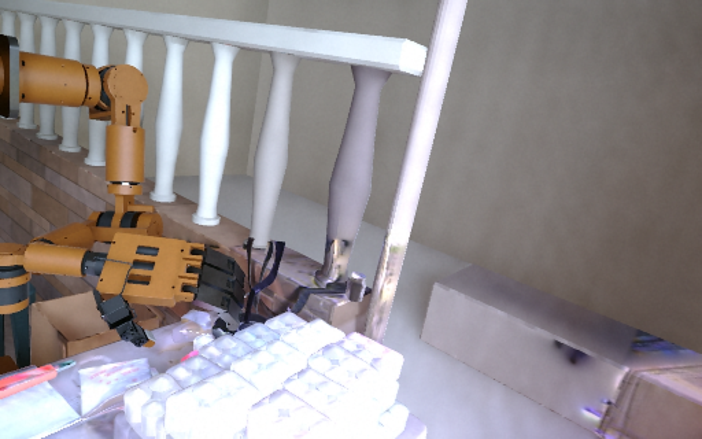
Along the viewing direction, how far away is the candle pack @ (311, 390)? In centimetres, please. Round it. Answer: About 67 centimetres.
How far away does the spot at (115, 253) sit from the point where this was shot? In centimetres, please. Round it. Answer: About 80 centimetres.
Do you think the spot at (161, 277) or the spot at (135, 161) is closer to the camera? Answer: The spot at (161, 277).
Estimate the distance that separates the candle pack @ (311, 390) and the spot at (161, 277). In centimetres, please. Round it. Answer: About 33 centimetres.
